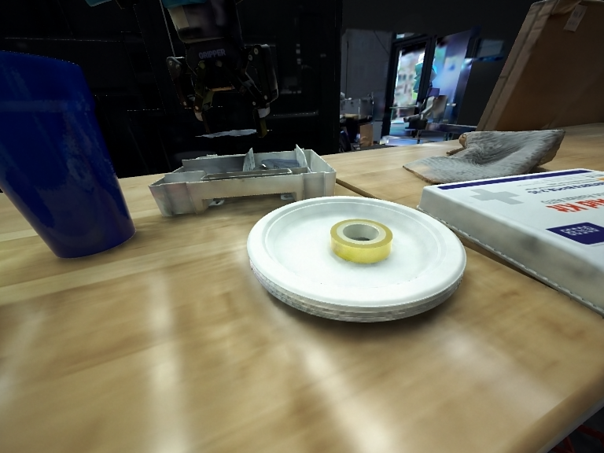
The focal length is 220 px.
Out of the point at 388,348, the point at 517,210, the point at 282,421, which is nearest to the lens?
the point at 282,421

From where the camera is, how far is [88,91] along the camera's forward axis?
0.181m

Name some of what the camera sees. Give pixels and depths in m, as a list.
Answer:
- blue cup (86,202): 0.185 m
- round white dish (285,259): 0.161 m
- yellow tape roll (381,231): 0.163 m
- gray knitted cloth (519,159): 0.334 m

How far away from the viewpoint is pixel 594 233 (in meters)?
0.144

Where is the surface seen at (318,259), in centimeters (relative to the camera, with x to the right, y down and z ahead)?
(1.2, 2.4, 15.9)

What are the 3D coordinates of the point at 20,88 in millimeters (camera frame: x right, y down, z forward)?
(-183, -89, 141)

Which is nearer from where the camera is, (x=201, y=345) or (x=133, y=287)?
(x=201, y=345)

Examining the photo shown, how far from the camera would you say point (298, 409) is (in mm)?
89

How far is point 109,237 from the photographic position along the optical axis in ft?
0.674

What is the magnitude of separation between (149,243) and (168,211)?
67 millimetres

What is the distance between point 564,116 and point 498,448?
1.442 m

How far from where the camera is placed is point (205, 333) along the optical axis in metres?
0.122

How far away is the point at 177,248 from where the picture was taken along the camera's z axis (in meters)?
0.205

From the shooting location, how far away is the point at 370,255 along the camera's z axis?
0.148 m

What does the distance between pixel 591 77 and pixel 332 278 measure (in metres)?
1.446

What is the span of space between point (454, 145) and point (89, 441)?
33.17 inches

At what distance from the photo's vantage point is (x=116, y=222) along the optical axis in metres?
0.209

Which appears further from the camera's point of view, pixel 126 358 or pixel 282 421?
pixel 126 358
